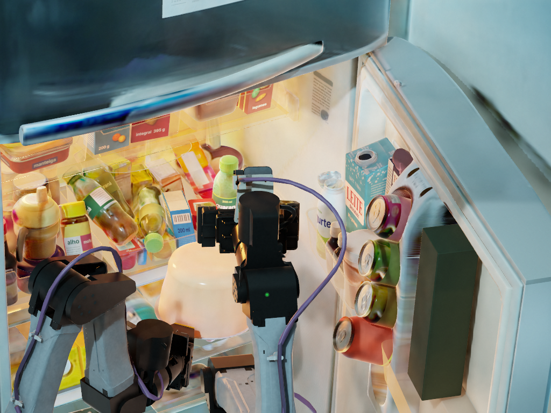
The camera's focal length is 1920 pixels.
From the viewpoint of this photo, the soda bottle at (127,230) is 3.17 meters away.
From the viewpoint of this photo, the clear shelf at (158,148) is 3.11 meters away.
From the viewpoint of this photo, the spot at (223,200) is 3.27 meters away.
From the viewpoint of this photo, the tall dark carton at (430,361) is 2.78 meters away.
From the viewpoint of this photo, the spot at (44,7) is 2.61 meters away.
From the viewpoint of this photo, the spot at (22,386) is 2.73 meters away.
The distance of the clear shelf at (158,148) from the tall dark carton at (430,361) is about 0.62 meters.
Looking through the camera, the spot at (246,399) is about 2.82 meters away.
